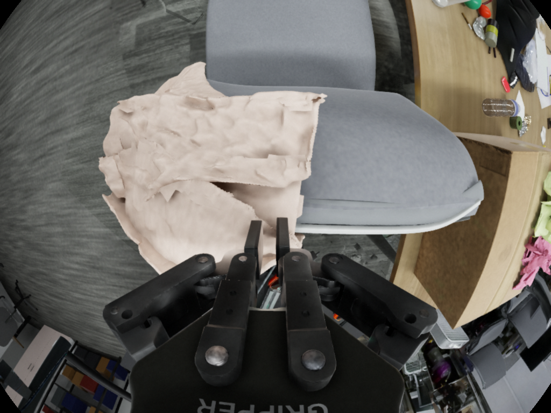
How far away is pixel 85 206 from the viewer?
1.303m

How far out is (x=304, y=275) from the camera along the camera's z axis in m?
0.092

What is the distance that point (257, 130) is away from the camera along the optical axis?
0.527 feet

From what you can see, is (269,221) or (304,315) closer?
(304,315)

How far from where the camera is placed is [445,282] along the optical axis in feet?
1.498

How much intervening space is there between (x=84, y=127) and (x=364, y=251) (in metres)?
2.135

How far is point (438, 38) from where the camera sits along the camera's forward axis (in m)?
0.367

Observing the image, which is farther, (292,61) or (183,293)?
(292,61)

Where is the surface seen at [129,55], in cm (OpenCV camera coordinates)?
(-87.9, -90.8, 94.1)

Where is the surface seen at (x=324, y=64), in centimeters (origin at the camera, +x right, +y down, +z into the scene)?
(14.3, -41.7, 56.3)

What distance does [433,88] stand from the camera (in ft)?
1.388

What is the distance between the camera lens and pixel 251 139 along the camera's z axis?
0.521ft

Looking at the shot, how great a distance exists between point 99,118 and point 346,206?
5.258ft

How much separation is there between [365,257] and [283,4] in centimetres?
151.4

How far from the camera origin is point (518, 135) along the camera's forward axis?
0.447 metres

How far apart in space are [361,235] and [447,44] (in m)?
1.220

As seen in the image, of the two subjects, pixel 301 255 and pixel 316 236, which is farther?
pixel 316 236

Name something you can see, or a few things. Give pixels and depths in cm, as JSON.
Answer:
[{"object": "small water bottle", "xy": [496, 104], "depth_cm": 37.3}, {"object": "pink cloth", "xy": [528, 246], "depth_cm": 29.0}]
